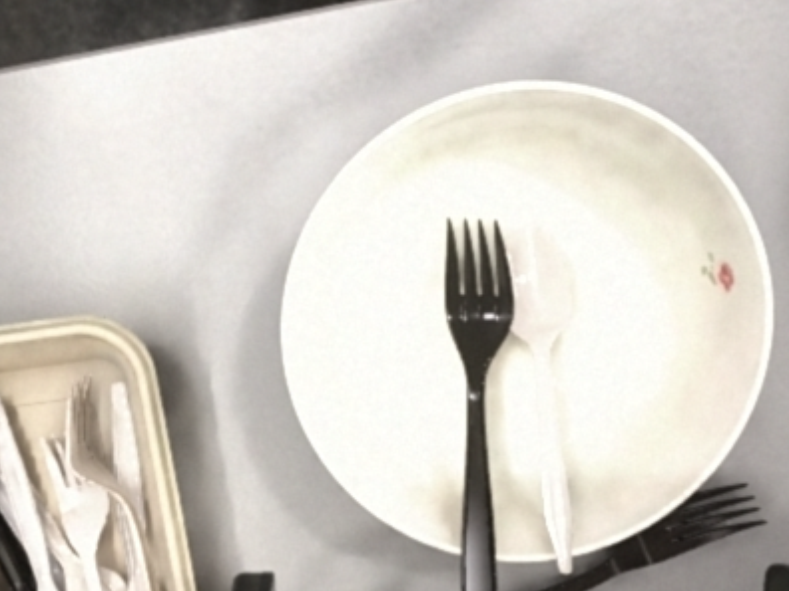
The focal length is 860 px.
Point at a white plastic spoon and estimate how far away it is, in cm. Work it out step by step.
Position in the image: (546, 265)
Edges: (535, 227), (559, 567)
Apparent size = √((559 - 535)² + (567 - 227)²) = 341 px
Physical size ≈ 14.1 cm
Depth = focal length · physical size / apparent size = 860 · 14.1 / 341 = 35.6 cm
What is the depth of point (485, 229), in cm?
37.0
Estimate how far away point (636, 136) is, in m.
0.32
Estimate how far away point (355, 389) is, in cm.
36.4
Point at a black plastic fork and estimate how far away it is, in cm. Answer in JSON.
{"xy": [477, 315], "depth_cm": 33.7}
